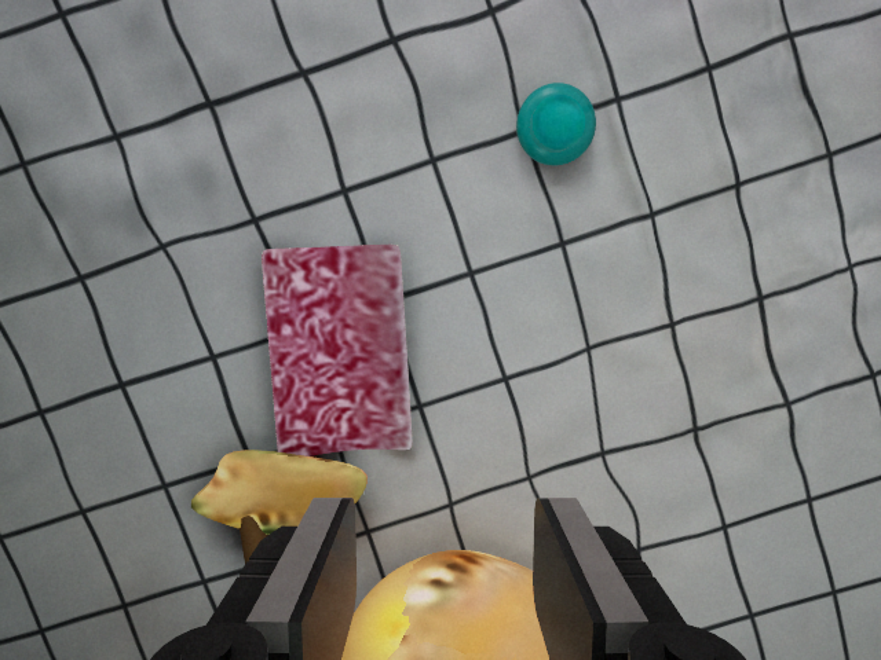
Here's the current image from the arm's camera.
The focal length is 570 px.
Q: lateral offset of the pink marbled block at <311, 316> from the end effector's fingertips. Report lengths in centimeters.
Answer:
left by 5.3
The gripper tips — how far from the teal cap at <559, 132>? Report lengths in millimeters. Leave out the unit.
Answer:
173
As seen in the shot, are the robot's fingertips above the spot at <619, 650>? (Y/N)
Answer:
Y
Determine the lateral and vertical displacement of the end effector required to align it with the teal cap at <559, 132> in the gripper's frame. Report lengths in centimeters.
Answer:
right by 4.5; up by 9.7
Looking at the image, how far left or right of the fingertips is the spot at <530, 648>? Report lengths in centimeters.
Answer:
right by 2.9
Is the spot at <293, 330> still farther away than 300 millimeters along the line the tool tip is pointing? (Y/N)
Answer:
N
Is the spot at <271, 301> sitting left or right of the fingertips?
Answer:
left
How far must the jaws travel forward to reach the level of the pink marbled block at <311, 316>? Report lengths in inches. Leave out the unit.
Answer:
5.5
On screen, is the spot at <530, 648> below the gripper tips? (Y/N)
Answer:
Y
